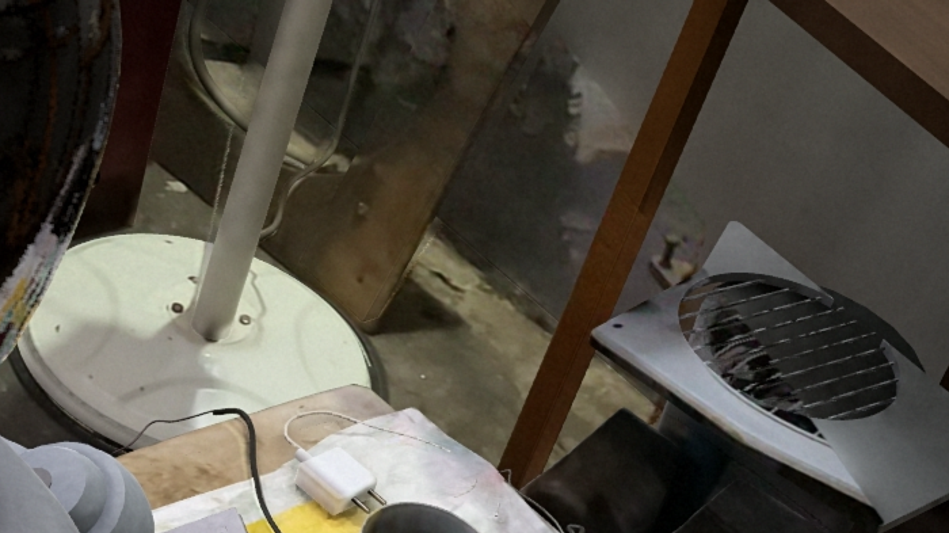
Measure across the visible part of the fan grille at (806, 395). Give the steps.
Physical size: about 28.3 cm
Opposite edges: (654, 516), (893, 327)
Size in pixels = sqrt((893 - 654)^2 + (516 - 327)^2) = 305 px
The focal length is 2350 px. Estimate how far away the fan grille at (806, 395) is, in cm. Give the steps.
Distance = focal length * physical size / size in pixels = 2350 * 28.3 / 305 = 218.0 cm
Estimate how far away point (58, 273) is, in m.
2.503
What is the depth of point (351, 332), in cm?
262.4
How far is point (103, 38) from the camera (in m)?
0.861
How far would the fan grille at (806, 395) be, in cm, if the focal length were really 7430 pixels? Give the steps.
Distance = focal length * physical size / size in pixels = 7430 * 28.3 / 305 = 689.4 cm
